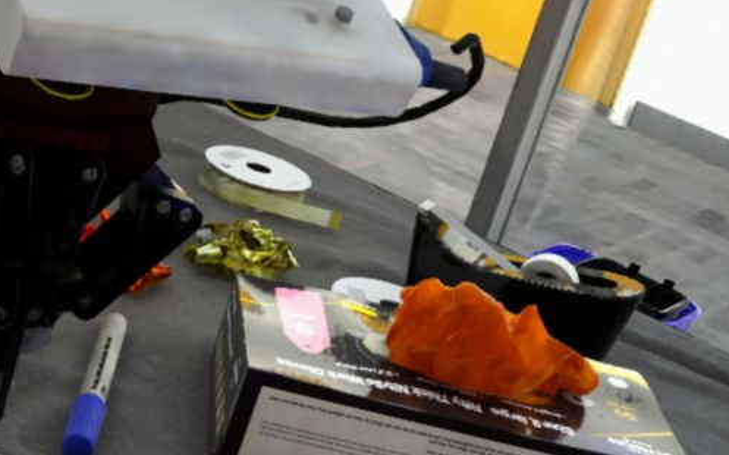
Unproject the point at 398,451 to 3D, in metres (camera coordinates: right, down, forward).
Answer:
(0.017, 0.111, 0.821)

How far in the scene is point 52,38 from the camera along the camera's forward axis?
1.460 ft

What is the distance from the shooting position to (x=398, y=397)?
0.82 metres

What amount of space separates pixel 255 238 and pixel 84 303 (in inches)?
19.47

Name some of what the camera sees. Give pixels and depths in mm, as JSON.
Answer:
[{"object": "orange glove", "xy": [473, 345], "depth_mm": 818}, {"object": "gold bow", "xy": [272, 254], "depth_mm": 1060}, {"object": "ribbon spool", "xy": [277, 193], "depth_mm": 1209}, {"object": "white marker", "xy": [109, 328], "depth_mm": 902}]

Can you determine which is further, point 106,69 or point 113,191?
point 113,191

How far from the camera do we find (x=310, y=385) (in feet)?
2.64

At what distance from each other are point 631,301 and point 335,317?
263 millimetres

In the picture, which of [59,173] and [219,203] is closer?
[59,173]

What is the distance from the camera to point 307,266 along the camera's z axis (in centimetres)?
113.8

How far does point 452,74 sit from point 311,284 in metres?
0.57

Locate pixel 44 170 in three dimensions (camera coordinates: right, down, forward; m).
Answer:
(-0.109, -0.019, 0.564)

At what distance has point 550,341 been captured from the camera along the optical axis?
844 millimetres

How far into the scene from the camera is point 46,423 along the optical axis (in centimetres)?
80.4

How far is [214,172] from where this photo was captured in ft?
3.98

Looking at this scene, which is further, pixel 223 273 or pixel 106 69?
pixel 223 273

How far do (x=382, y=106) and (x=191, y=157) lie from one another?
0.78m

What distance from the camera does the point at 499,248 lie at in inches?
51.78
